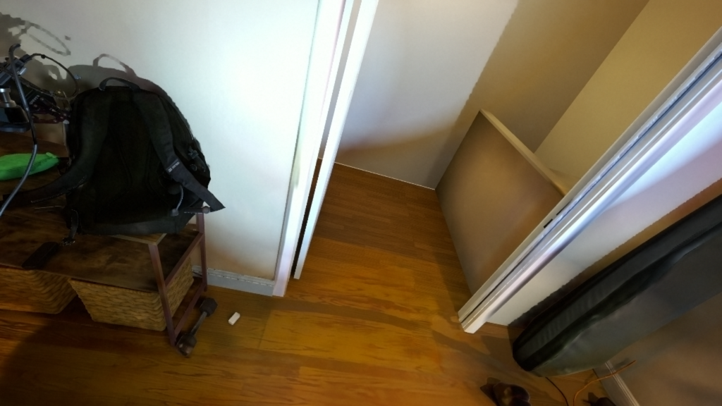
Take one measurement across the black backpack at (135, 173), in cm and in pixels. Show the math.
True size ~ 44.7 cm
Endpoints: (99, 235), (174, 108)
Size in pixels = sqrt((174 - 99)**2 + (235 - 108)**2) = 147 px
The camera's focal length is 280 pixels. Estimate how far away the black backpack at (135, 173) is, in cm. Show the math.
Distance = focal length * true size / size in pixels = 280 * 44.7 / 147 = 85.1 cm
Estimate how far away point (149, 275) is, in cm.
107.4
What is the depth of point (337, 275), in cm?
190.6
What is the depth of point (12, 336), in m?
1.17
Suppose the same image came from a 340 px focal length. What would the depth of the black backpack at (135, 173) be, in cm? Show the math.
Distance = focal length * true size / size in pixels = 340 * 44.7 / 147 = 103.4 cm
